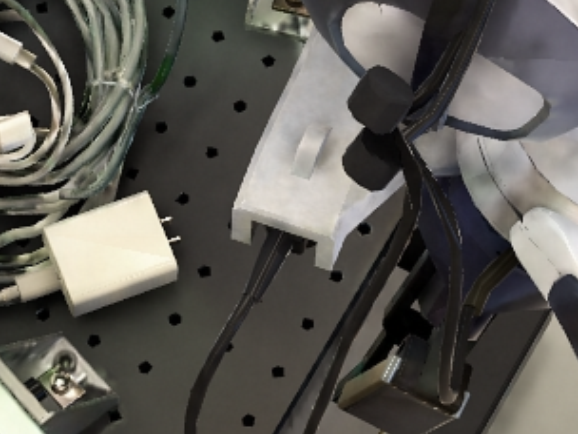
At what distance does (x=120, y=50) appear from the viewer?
58.88 inches

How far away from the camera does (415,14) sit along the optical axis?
41.58 inches

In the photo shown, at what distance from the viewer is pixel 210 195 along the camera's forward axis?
1483mm

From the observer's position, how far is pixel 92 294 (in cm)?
144.2

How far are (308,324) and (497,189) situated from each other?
0.306 meters

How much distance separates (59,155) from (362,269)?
0.138m

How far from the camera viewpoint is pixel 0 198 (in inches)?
57.91

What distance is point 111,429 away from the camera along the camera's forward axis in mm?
1440

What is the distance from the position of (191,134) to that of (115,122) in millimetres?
37

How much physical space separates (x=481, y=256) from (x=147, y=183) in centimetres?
30.6

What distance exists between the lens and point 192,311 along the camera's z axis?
4.794 ft

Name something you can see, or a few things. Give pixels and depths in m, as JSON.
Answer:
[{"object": "white power adapter", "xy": [139, 261], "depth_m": 1.448}]

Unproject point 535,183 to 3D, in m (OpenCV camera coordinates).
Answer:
(0.083, -0.011, 1.147)

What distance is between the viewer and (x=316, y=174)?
1.165m

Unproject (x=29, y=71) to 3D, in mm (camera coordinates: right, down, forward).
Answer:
(-114, -64, 1508)
